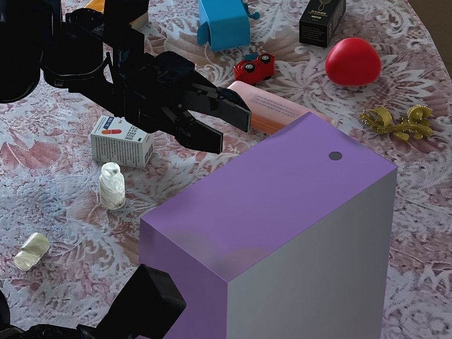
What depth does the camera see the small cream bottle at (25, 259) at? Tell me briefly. Somewhere near 2.34 m.
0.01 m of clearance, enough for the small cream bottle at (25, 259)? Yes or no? no
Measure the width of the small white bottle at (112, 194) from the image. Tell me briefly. Roughly 0.03 m.
